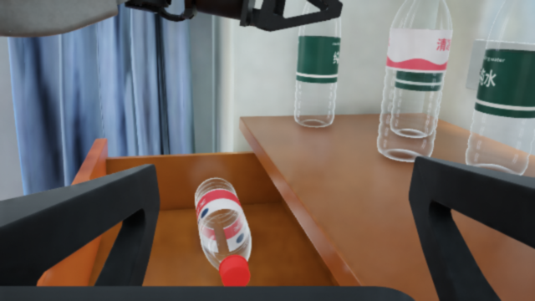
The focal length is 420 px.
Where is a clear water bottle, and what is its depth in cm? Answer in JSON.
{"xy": [416, 54], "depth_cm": 45.0}
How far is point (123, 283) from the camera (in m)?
0.098
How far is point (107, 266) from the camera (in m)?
0.101
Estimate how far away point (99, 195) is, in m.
0.082
